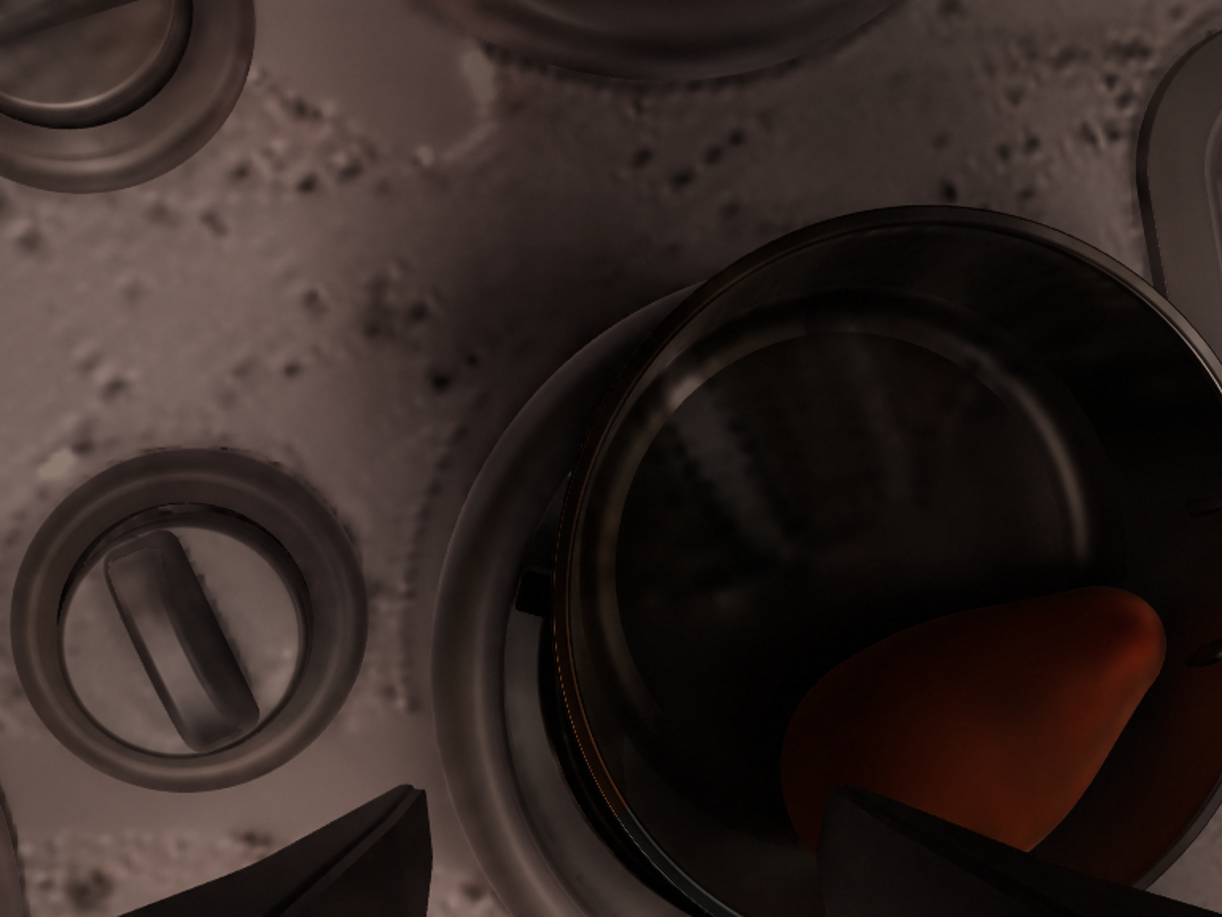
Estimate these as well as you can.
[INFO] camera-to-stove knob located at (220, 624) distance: 0.168 m
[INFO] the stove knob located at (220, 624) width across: 0.037 m
